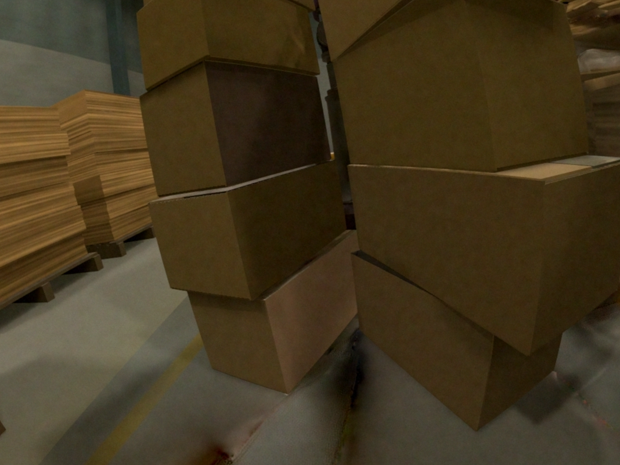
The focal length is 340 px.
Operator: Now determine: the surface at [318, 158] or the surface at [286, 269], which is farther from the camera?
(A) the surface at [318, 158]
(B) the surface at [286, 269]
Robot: A
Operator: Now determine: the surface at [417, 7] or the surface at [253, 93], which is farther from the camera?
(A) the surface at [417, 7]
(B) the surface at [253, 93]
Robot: B
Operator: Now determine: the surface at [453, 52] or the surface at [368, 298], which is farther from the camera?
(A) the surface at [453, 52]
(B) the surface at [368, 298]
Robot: B
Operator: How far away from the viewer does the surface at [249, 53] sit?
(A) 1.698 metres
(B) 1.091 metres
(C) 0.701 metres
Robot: C
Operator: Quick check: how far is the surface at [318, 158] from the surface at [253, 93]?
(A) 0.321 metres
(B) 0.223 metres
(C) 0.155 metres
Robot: A
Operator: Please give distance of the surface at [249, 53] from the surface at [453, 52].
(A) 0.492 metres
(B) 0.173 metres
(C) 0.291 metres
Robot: A
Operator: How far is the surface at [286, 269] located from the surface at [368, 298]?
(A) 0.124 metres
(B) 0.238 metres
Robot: B
